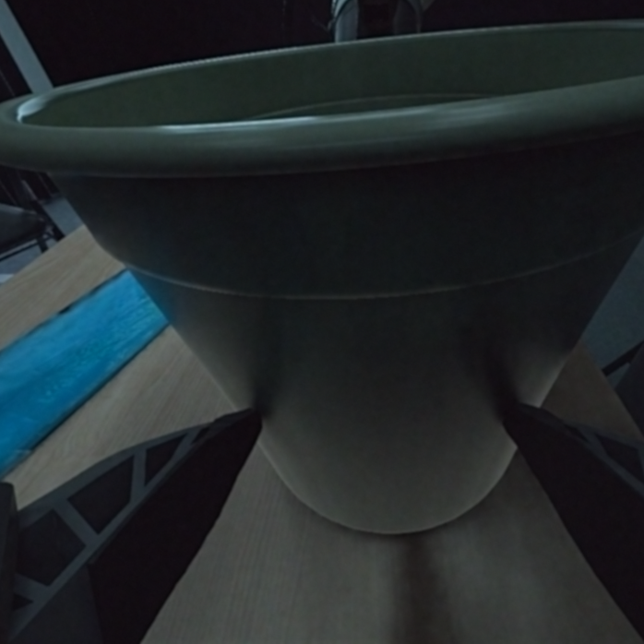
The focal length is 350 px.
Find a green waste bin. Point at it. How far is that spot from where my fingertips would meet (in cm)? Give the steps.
Where the fingertips would meet: at (381, 429), depth ≈ 11.5 cm
Green waste bin: at (351, 201), depth ≈ 4.9 cm
Forward = object depth - fingertip depth = 4.9 - 11.5 = -6.6 cm
Right of the fingertips ≈ -0.9 cm
Down from the fingertips ≈ -5.9 cm
Straight-line distance = √(forward² + right² + down²) = √((-6.6)² + (-0.9)² + (-5.9)²) = 8.9 cm
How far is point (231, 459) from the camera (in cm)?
9.6
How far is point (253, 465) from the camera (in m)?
0.221
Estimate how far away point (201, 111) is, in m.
0.179
